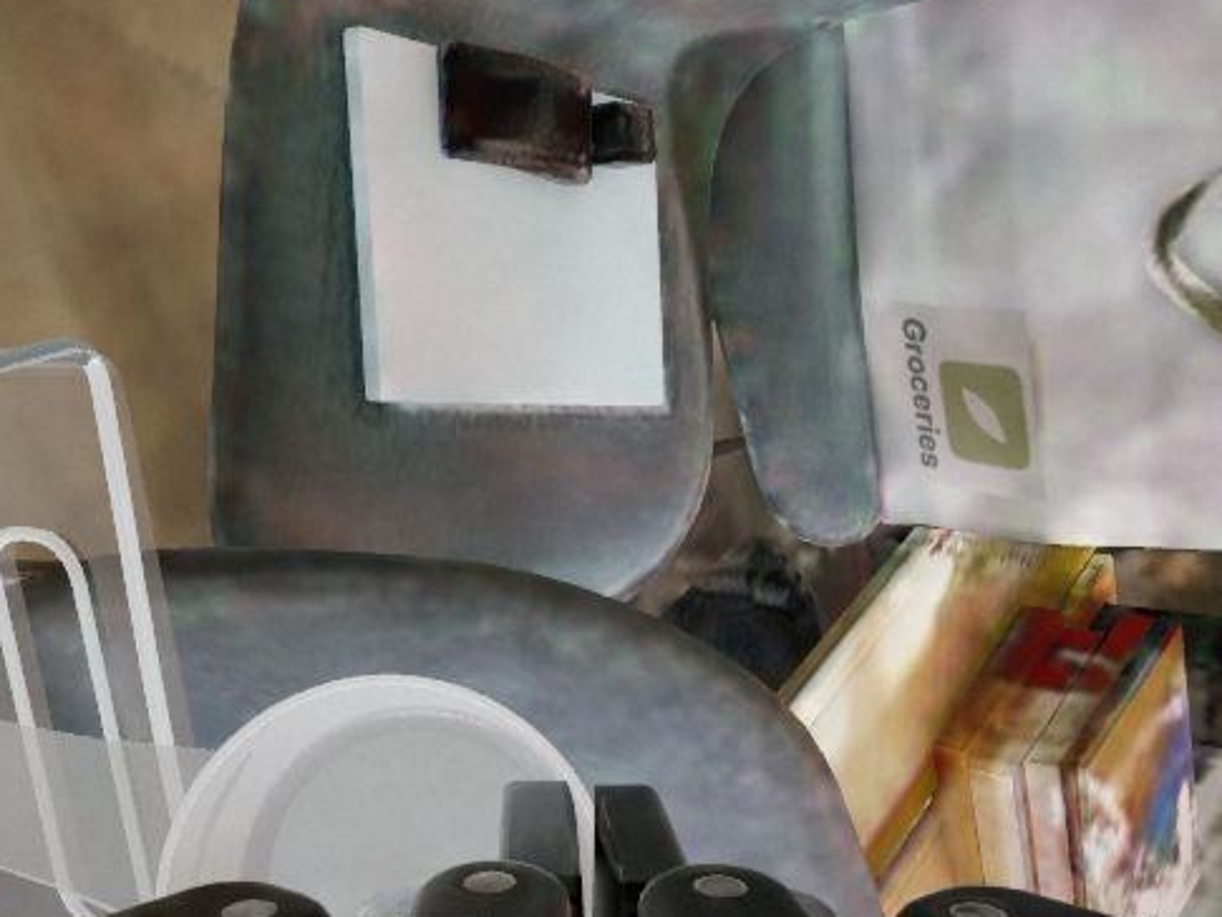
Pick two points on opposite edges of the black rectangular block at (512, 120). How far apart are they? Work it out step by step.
Actual size ≈ 6.5 cm
Edge pixels: (502, 166), (528, 55)
Size in pixels = √((528 − 502)² + (166 − 55)²) = 114 px
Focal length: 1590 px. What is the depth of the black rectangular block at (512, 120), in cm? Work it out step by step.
Depth = focal length × actual size ÷ size in pixels = 1590 × 6.5 ÷ 114 = 90.7 cm
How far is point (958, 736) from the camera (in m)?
1.537
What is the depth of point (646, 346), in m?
1.073
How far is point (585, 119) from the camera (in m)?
0.968
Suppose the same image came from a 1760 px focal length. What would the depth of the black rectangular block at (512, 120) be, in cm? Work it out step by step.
Depth = focal length × actual size ÷ size in pixels = 1760 × 6.5 ÷ 114 = 100.4 cm
